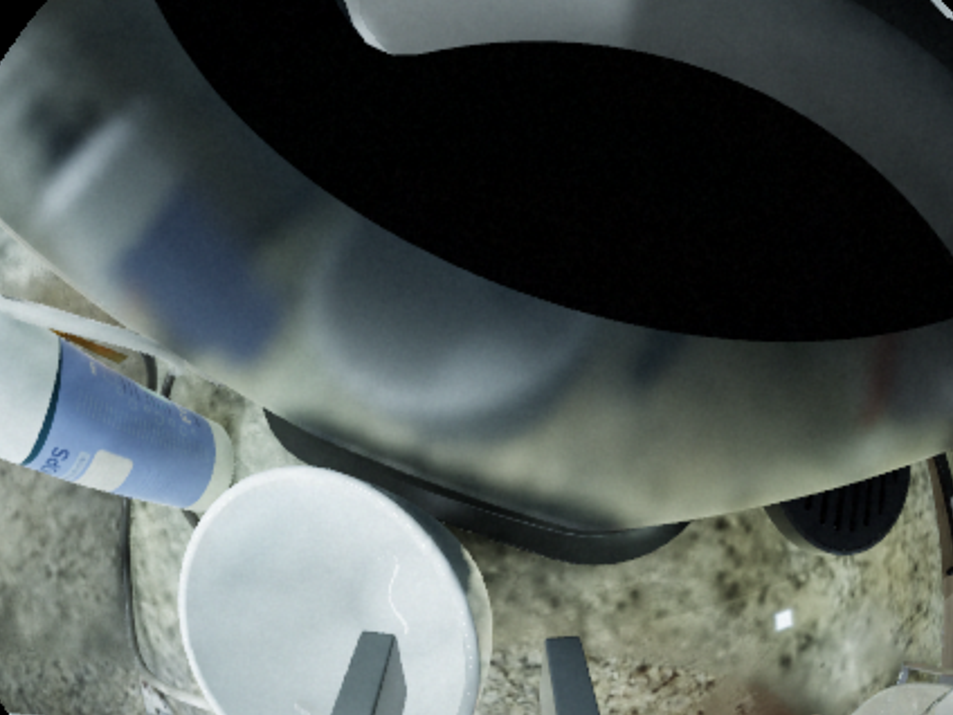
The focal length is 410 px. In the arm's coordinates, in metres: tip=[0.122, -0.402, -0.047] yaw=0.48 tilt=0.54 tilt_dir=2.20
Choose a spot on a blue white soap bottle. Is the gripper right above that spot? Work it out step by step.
Blue white soap bottle: at (180, 466)
Spot straight below the gripper: (477, 657)
Gap right in the image: about -0.169 m
Gap up in the image: about 0.050 m
Image right, in the arm's axes = (cos(yaw), sin(yaw)) = (cos(0.48), sin(0.48)) = (0.887, 0.462)
Image up, in the arm's axes = (-sin(yaw), cos(yaw)) = (-0.462, 0.887)
Move = gap right * image right + gap up * image up = -0.169 * (0.887, 0.462) + 0.050 * (-0.462, 0.887) = (-0.173, -0.034) m
Goal = tip + move = (0.122, -0.402) + (-0.173, -0.034) = (-0.051, -0.436) m
Distance to move = sqrt((-0.173)^2 + (-0.034)^2) = 0.176 m
Lined up (within 0.02 m)? 0.176 >= 0.02, so no
